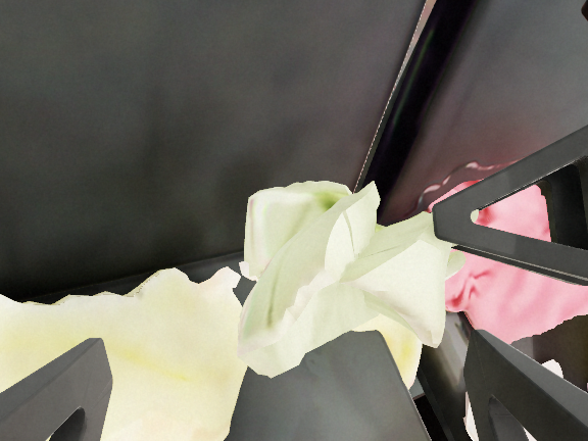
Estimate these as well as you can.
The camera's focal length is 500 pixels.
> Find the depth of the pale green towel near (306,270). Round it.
8 inches
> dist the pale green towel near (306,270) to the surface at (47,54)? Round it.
7 inches
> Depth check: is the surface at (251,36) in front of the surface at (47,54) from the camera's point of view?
No
